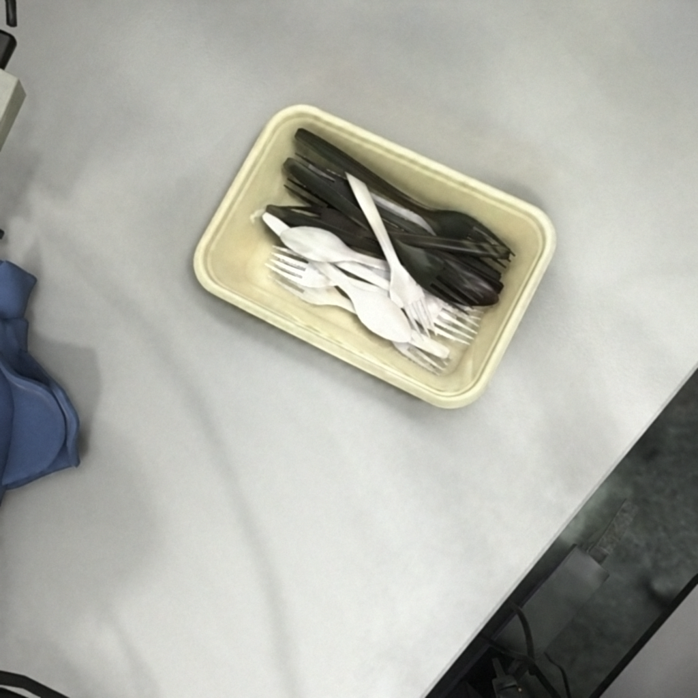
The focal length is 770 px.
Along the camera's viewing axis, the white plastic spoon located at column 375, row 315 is 21.4 in out.
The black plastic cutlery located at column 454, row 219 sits 21.8 in from the camera.
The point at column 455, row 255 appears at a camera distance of 22.1 in.
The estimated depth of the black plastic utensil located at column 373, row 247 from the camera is 22.1 in.
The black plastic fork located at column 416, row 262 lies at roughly 21.6 in from the camera.
